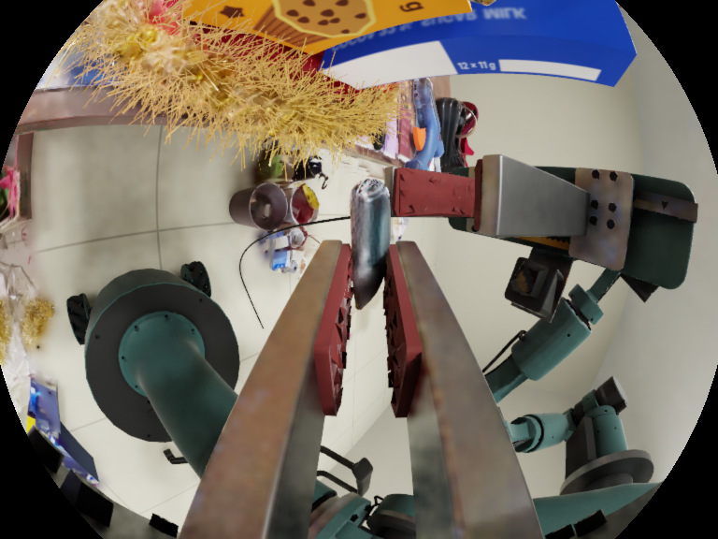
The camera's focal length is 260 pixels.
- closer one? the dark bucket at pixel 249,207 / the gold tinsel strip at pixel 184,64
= gold tinsel strip
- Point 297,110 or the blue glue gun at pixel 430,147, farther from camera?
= blue glue gun at pixel 430,147
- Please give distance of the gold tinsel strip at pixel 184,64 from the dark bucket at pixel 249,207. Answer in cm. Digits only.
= 75.7
